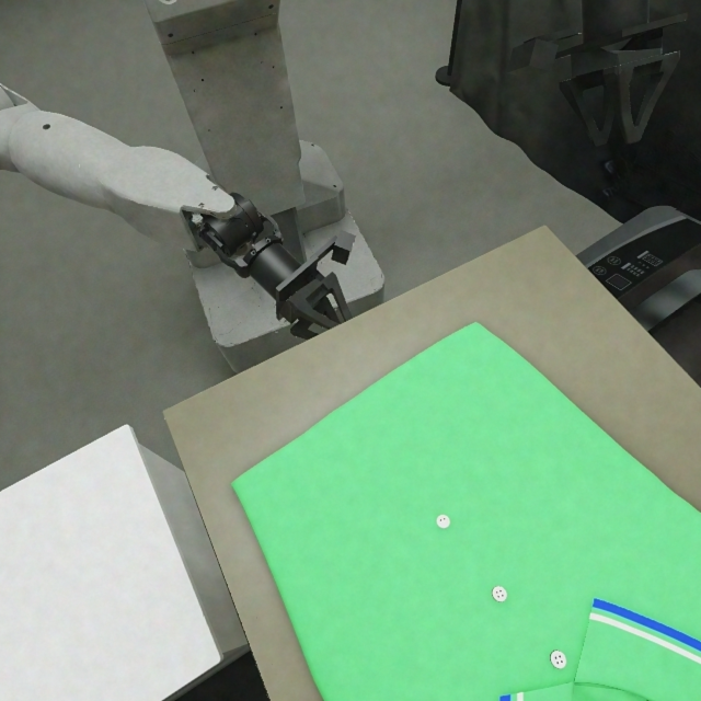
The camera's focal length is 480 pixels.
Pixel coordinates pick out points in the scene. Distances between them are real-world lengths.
1. Q: distance between the spot at pixel (127, 406) and the spot at pixel (618, 454)? Answer in a sentence.
The spot at pixel (127, 406) and the spot at pixel (618, 454) are 1398 mm apart.
2. Depth of the spot at pixel (445, 150) from the viewer? Answer in a sentence.
Along the camera's viewing axis, the spot at pixel (445, 150) is 1890 mm out.
3. what is the distance from camera to the spot at pixel (2, 409) minus the distance to the spot at pixel (455, 587)
Answer in a sentence.
Taking the spot at pixel (455, 587) as the reference, the spot at pixel (2, 409) is farther away by 1127 mm.
4. Could you estimate how far the spot at pixel (627, 642) is from the camera? Answer in a sentence.
Along the camera's viewing axis, the spot at pixel (627, 642) is 335 mm out.
